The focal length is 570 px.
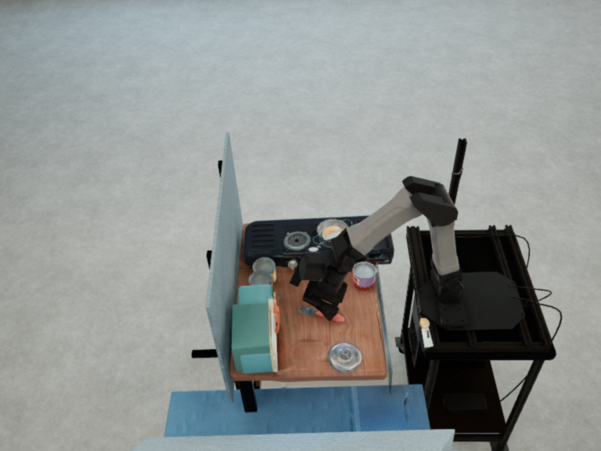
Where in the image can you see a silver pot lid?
(347, 362)

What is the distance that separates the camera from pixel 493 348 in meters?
1.56

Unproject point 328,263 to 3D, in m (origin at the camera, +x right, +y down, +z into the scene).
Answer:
(0.069, 0.094, 1.414)

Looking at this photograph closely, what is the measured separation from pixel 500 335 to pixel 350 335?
42.8 centimetres

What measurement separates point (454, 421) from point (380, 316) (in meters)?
0.63

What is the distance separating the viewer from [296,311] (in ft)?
5.35

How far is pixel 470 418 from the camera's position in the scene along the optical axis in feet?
6.47

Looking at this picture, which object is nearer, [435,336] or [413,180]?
[413,180]

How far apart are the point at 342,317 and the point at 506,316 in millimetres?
454

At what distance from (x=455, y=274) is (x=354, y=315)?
0.30 m

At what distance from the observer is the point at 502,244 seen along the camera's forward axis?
1862 millimetres

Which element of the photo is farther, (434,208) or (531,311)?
(531,311)

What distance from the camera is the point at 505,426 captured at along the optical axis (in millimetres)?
1890

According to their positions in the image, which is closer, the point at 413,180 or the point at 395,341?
the point at 413,180

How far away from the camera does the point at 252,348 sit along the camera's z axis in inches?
54.81

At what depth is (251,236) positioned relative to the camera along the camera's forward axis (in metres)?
1.79

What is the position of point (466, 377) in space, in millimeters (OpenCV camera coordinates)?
(607, 552, 2088)

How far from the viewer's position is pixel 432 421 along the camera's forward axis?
1970 millimetres
